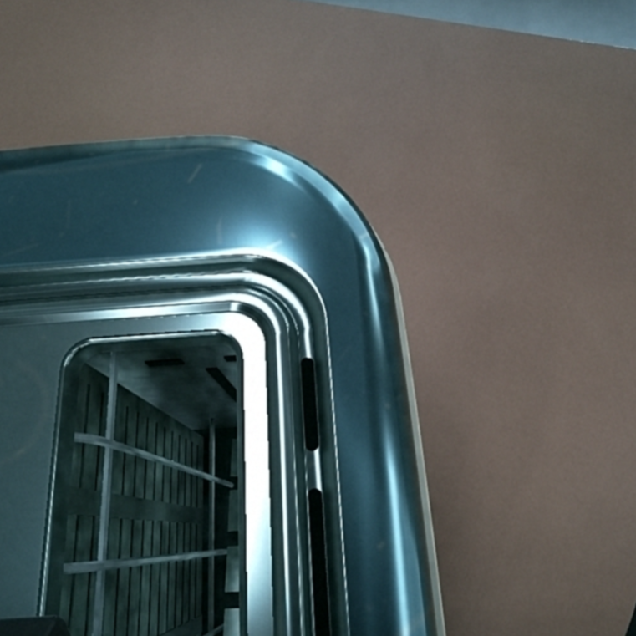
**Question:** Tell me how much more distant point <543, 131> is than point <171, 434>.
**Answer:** ~191 mm

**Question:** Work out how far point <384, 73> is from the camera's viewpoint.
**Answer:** ~435 mm

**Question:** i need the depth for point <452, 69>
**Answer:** ~434 mm

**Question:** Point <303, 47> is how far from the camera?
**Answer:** ~448 mm

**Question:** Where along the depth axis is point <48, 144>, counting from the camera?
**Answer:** ~420 mm

